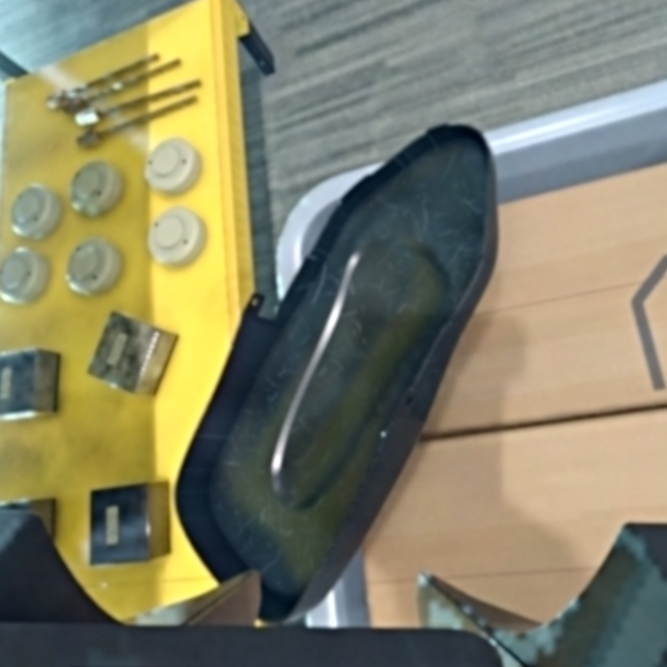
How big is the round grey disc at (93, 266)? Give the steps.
Physical span ≈ 9.1 cm
Opposite edges: (85, 293), (103, 239)
Span in the image = √((103 − 85)² + (293 − 239)²) = 57 px
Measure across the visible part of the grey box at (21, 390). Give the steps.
Physical span ≈ 10.5 cm
Opposite edges: (20, 417), (25, 349)
Span in the image = √((25 − 20)² + (417 − 349)²) = 68 px
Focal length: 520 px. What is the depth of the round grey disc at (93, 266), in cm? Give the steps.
Distance = focal length × physical span / span in the image = 520 × 9.1 / 57 = 83.0 cm
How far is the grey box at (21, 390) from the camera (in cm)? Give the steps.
Distance = focal length × physical span / span in the image = 520 × 10.5 / 68 = 80.3 cm
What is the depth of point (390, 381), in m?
0.328
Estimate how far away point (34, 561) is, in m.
0.047
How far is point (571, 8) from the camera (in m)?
0.932
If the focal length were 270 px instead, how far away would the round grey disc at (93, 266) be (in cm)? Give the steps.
Distance = focal length × physical span / span in the image = 270 × 9.1 / 57 = 43.1 cm
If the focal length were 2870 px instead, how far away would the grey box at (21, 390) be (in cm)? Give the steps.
Distance = focal length × physical span / span in the image = 2870 × 10.5 / 68 = 443.2 cm
